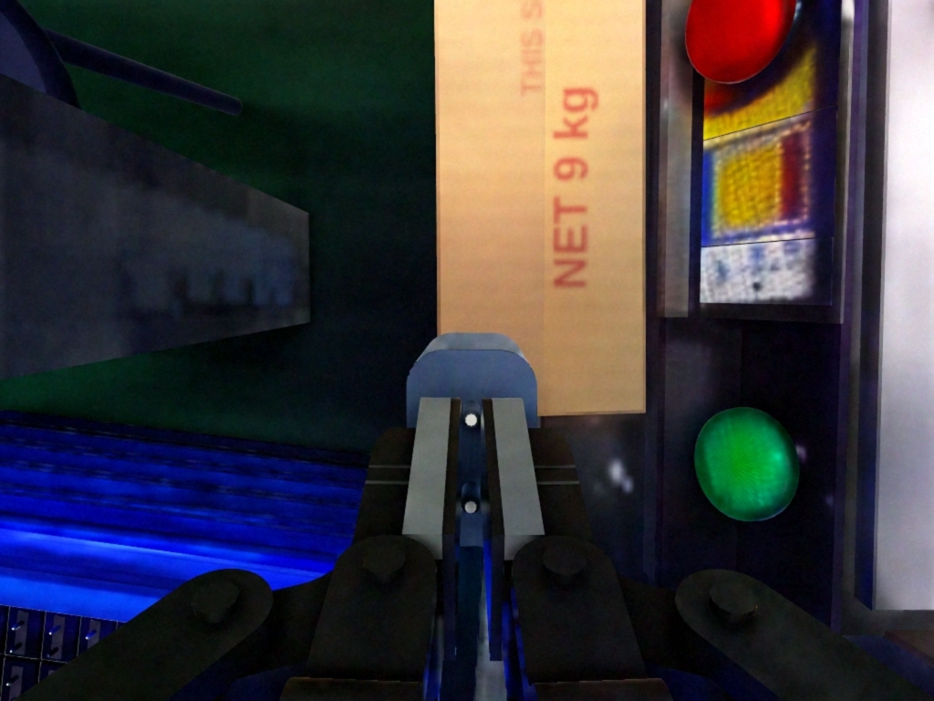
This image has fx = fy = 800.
How much must you move, and which ways, to put your fingers on the green button at x=759, y=477? Reply in plain English.
Move 9.5cm right, 7.9cm down and 10.6cm forward.
How far laterally do the gripper fingers have to travel to be aligned with the brown cardboard at x=581, y=271? Reply in plain English.
Roughly 4.3cm right.
How deep is the brown cardboard at x=581, y=271 relative to the fingertips, in the gripper's pointing direction? Reply in plain English.
The brown cardboard at x=581, y=271 is 17.7cm ahead.
